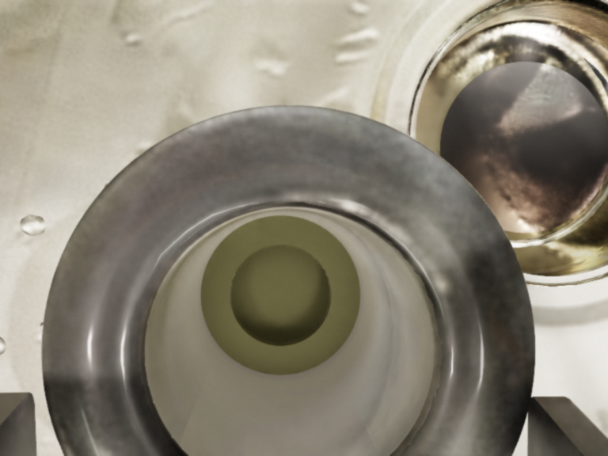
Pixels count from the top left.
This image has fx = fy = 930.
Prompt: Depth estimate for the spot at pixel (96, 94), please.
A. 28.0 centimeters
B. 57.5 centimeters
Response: A. 28.0 centimeters

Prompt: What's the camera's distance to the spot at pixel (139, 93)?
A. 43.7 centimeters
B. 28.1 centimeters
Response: B. 28.1 centimeters

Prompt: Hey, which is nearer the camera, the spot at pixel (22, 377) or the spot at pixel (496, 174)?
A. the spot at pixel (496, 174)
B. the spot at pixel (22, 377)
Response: B. the spot at pixel (22, 377)

